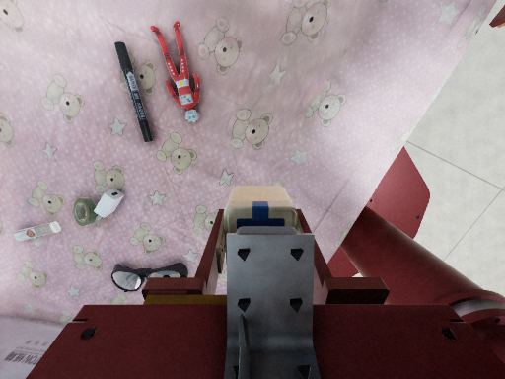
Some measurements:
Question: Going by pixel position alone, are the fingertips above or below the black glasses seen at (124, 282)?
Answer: Above.

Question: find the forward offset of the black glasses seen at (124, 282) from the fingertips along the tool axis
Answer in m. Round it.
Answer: 0.14

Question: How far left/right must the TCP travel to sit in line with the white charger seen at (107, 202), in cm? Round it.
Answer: 25 to the left

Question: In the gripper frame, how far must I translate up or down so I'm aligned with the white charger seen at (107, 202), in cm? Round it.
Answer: 8 down

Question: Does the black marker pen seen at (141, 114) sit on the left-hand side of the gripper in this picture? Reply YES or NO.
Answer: YES.

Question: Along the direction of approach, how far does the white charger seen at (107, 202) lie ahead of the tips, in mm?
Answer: 167

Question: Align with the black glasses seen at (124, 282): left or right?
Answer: left

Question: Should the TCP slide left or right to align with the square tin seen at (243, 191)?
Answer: left

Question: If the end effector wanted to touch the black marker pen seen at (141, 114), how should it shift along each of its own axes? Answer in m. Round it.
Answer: 0.18 to the left, then 0.05 up, then 0.21 forward

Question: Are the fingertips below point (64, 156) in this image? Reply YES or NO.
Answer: YES.

